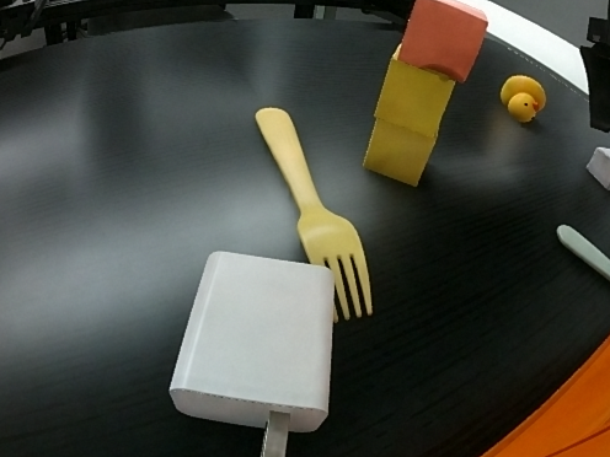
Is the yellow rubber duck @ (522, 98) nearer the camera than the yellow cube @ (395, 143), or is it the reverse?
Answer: yellow cube
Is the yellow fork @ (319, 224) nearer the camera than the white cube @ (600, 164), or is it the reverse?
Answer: yellow fork
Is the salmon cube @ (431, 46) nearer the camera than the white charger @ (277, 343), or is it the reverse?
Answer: white charger
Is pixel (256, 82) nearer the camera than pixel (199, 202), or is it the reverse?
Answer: pixel (199, 202)
